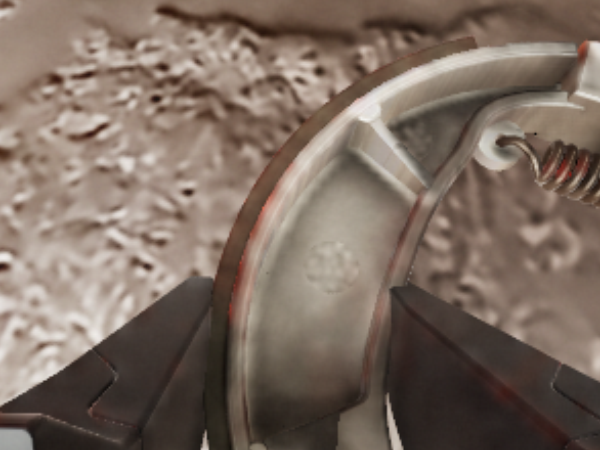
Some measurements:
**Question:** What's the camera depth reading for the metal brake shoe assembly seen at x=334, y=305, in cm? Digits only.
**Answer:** 10.7

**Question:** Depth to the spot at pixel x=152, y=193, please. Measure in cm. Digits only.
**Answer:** 19.7

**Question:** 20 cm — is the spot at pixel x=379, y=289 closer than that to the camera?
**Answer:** yes

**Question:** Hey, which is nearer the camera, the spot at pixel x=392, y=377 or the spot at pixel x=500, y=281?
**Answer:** spot at pixel x=392, y=377

